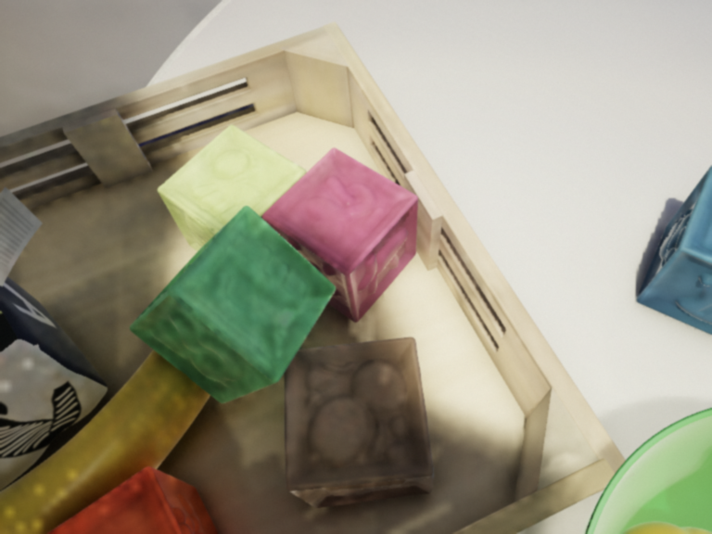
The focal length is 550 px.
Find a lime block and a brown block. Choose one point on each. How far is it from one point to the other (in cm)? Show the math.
Lime block: pixel (241, 174), depth ≈ 27.6 cm
Brown block: pixel (368, 451), depth ≈ 20.7 cm
Difference across the image ≈ 13.0 cm
Depth difference = 27.6 - 20.7 = 6.9 cm
Total distance = √(difference across the image² + depth difference²) = √(13.0² + 6.9²) = 14.7 cm
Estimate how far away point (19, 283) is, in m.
0.315
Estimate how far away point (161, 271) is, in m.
0.312
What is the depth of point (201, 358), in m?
0.231
